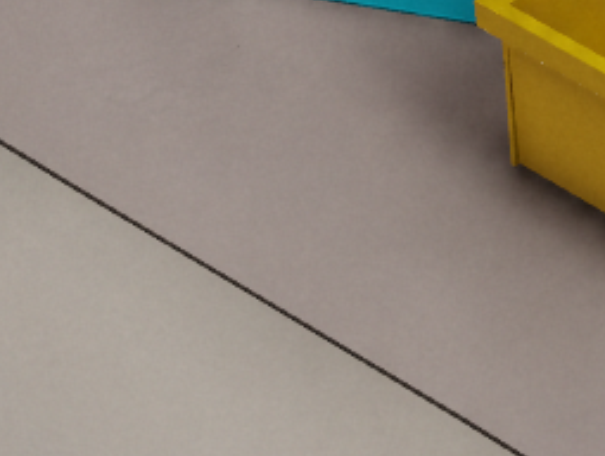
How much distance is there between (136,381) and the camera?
161.1 centimetres

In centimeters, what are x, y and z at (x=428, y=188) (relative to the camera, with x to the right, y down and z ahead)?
(4.5, -1.4, 167.2)

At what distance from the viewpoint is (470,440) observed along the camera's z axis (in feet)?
5.196

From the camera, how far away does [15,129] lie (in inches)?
67.07

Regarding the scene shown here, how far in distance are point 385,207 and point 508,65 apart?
0.069 meters

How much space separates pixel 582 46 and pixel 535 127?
0.055 metres

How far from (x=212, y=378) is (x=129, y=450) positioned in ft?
0.139

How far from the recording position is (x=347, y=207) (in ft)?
5.468

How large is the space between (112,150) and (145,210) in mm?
34

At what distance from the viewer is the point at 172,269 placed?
1650 millimetres

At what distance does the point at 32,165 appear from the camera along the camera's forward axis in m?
1.691

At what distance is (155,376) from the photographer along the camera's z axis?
161.2 centimetres

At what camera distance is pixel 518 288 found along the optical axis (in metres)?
1.634

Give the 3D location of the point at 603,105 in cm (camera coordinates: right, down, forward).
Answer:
(10.4, -4.2, 161.7)

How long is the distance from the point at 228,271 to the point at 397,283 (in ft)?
0.195

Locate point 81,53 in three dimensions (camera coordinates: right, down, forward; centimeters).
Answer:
(-8.1, -6.4, 173.2)

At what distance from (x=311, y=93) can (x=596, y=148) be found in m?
0.126

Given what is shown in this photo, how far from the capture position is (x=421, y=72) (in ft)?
5.632
